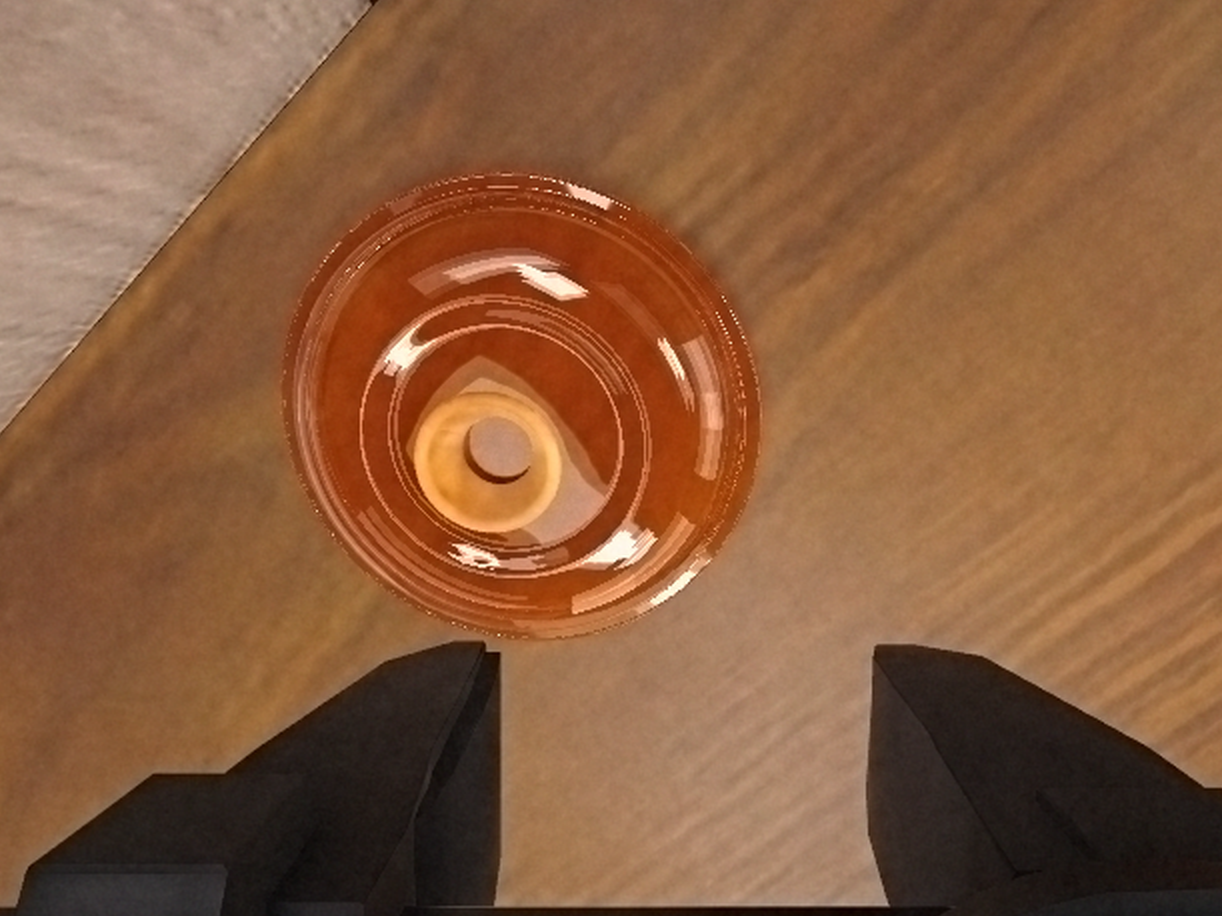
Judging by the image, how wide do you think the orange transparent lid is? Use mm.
~87 mm
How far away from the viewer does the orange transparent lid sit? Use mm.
~135 mm
